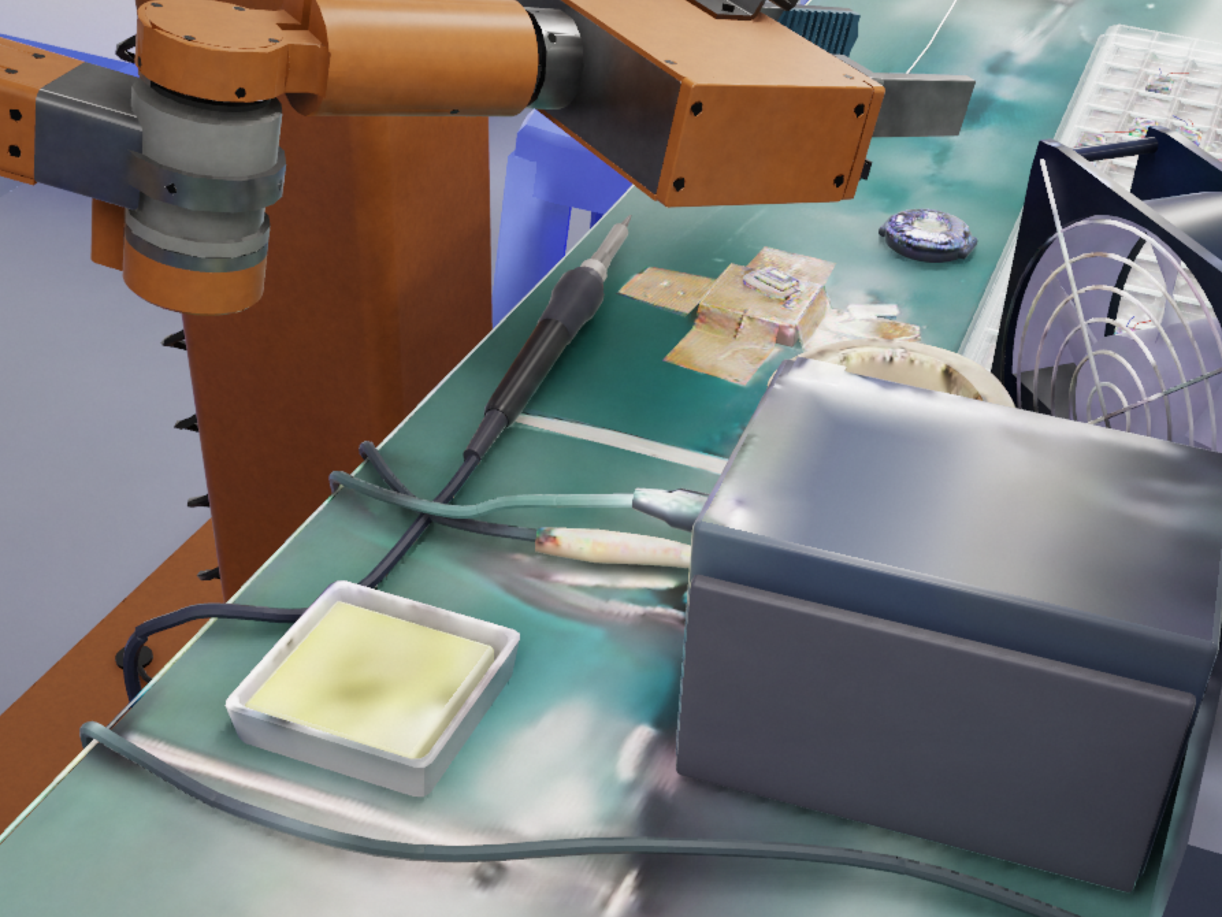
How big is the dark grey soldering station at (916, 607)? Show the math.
Real size ≈ 15.4 cm
Edges: (691, 551), (1208, 681)
Size in pixels = sqrt((1208 - 691)^2 + (681 - 551)^2) = 533 px
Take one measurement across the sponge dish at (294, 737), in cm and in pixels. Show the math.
Real size ≈ 7.6 cm
Edges: (268, 651), (481, 718)
Size in pixels = sqrt((481 - 268)^2 + (718 - 651)^2) = 223 px
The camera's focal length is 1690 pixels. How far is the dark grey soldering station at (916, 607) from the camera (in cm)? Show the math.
Depth = focal length * real size / size in pixels = 1690 * 15.4 / 533 = 48.8 cm
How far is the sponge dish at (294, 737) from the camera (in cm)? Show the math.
Depth = focal length * real size / size in pixels = 1690 * 7.6 / 223 = 57.6 cm
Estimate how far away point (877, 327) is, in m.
0.805
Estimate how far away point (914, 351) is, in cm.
67.5
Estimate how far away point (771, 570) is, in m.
0.500
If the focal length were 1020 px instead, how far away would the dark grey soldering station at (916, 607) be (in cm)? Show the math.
Depth = focal length * real size / size in pixels = 1020 * 15.4 / 533 = 29.5 cm
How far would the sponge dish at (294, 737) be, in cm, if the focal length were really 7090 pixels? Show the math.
Depth = focal length * real size / size in pixels = 7090 * 7.6 / 223 = 241.6 cm
